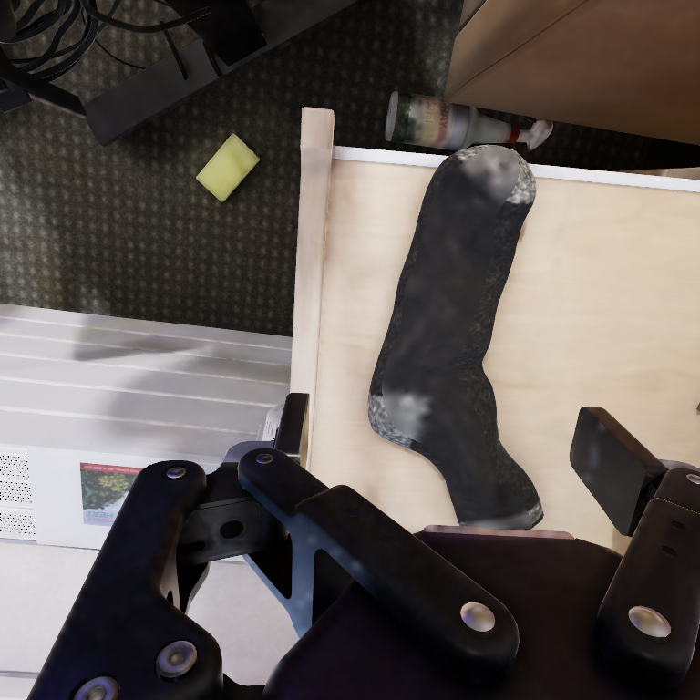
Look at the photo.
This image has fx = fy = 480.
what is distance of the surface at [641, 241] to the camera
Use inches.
Along the camera's viewing axis, the surface at [641, 241] is 13.7 inches out.
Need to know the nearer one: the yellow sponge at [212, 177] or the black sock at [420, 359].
Between the yellow sponge at [212, 177] and the black sock at [420, 359], the one closer to the camera is the black sock.
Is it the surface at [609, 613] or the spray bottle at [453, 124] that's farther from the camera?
Between the spray bottle at [453, 124] and the surface at [609, 613], the one that lies farther from the camera is the spray bottle at [453, 124].
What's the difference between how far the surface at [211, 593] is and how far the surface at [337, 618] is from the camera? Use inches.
The depth of the surface at [211, 593] exceeds that of the surface at [337, 618] by 16.8 inches.
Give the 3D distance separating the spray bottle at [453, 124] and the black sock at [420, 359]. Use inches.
The straight-line distance between the spray bottle at [453, 124] and the black sock at [420, 359] is 27.3 inches.
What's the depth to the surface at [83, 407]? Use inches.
Seen from the camera, the surface at [83, 407] lies at a depth of 22.5 inches.
